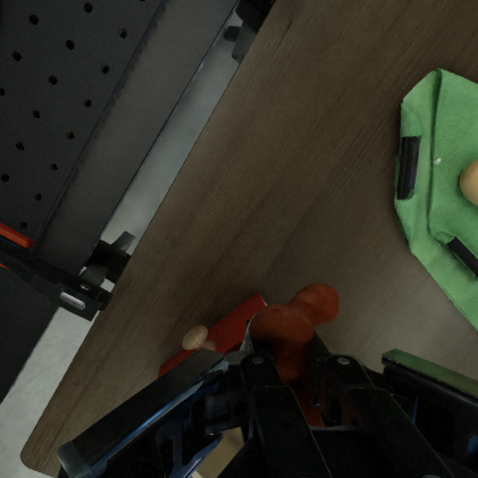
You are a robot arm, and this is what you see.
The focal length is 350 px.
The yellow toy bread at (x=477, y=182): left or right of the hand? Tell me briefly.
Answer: Confirmed: right.
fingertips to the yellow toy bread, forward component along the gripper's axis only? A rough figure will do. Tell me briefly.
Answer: The yellow toy bread: 12 cm.
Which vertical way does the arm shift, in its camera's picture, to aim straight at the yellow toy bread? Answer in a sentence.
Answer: Shift up.
